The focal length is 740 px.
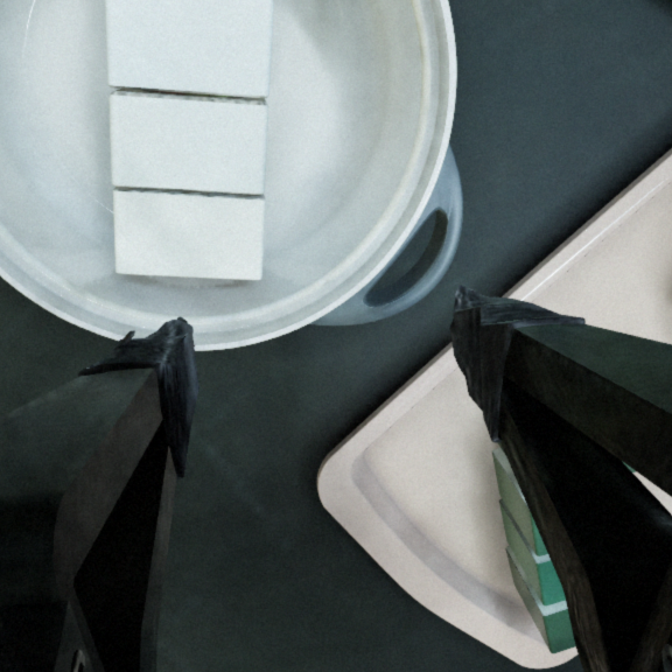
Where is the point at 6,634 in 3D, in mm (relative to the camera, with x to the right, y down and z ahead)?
(-32, 29, 69)

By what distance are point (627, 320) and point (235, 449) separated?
5.66 inches

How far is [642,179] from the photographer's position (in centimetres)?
23.2

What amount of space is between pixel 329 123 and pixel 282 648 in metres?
0.208

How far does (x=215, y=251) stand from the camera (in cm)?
18.6

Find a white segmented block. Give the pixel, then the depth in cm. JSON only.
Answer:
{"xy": [174, 56], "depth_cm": 16.8}

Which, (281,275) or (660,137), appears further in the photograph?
(660,137)

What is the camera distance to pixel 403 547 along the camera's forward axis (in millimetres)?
273

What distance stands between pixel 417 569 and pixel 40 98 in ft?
0.670

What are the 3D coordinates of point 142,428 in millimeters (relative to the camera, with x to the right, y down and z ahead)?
(-28, 14, 107)

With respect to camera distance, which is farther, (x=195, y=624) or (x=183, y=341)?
(x=195, y=624)

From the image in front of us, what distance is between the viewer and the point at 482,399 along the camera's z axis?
5.43 inches

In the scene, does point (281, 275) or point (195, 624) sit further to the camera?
point (195, 624)

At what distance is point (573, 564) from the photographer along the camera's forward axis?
0.111m

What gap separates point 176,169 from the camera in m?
0.177

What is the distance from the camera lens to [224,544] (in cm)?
27.6

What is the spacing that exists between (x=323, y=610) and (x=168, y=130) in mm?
203

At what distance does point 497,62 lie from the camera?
0.223 m
